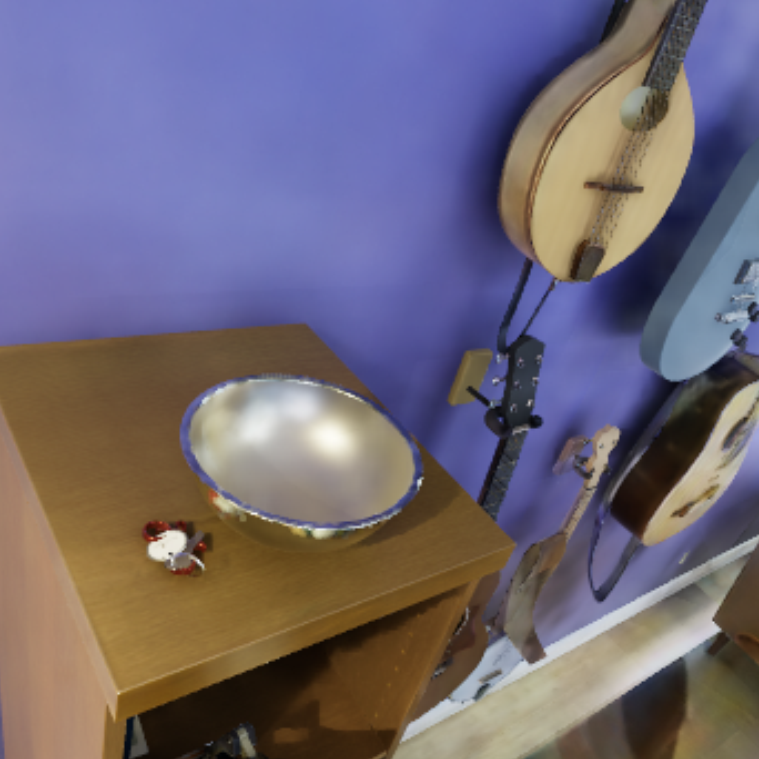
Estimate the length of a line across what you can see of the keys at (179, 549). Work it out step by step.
Physical span ≈ 4.4 cm
Opposite edges: (146, 549), (206, 549)
Span in the image = 206 − 146 = 60 px
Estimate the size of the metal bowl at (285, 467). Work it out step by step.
Physical span ≈ 18.9 cm
Opposite edges: (189, 462), (421, 462)
Span in the image = 421 − 189 = 232 px
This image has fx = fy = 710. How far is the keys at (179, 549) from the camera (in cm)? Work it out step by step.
Depth = focal length × physical span / span in the image = 710 × 4.4 / 60 = 52.1 cm
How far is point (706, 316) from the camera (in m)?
1.205
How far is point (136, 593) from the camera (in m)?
0.508
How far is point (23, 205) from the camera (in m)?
0.639
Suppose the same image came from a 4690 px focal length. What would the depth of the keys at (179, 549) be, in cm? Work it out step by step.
Depth = focal length × physical span / span in the image = 4690 × 4.4 / 60 = 343.9 cm
